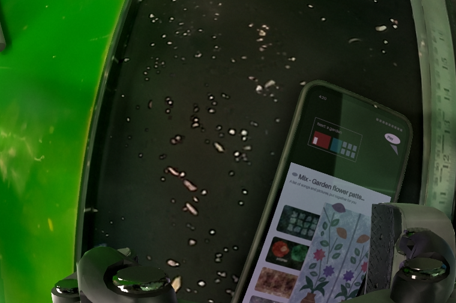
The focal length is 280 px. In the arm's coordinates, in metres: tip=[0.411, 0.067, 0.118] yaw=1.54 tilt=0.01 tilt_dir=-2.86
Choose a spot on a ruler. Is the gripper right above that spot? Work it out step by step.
Ruler: pixel (436, 3)
Spot straight below the gripper: (247, 241)
Gap right in the picture ≈ 0.160 m
Gap up in the picture ≈ 0.178 m
Picture right, in the arm's axes = (cos(yaw), sin(yaw)) = (cos(1.54), sin(1.54)) = (0.031, 1.000)
Picture up, in the arm's axes = (-sin(yaw), cos(yaw)) = (-1.000, 0.031)
Move = gap right * picture right + gap up * picture up = 0.160 * (0.031, 1.000) + 0.178 * (-1.000, 0.031) = (-0.173, 0.166) m
New position = tip + move = (0.411, 0.067) + (-0.173, 0.166) = (0.238, 0.233) m
Length of the move = sqrt((-0.173)^2 + 0.166^2) = 0.240 m
Lined up (within 0.02 m)? 0.240 >= 0.02, so no
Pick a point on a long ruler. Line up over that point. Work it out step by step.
Long ruler: pixel (422, 63)
Spot straight below the gripper: (247, 241)
Gap right in the picture ≈ 0.129 m
Gap up in the picture ≈ 0.118 m
Picture right, in the arm's axes = (cos(yaw), sin(yaw)) = (cos(1.54), sin(1.54)) = (0.031, 1.000)
Picture up, in the arm's axes = (-sin(yaw), cos(yaw)) = (-1.000, 0.031)
Move = gap right * picture right + gap up * picture up = 0.129 * (0.031, 1.000) + 0.118 * (-1.000, 0.031) = (-0.114, 0.133) m
New position = tip + move = (0.411, 0.067) + (-0.114, 0.133) = (0.297, 0.200) m
Length of the move = sqrt((-0.114)^2 + 0.133^2) = 0.175 m
Lined up before the move (within 0.02 m)? 0.175 >= 0.02, so no
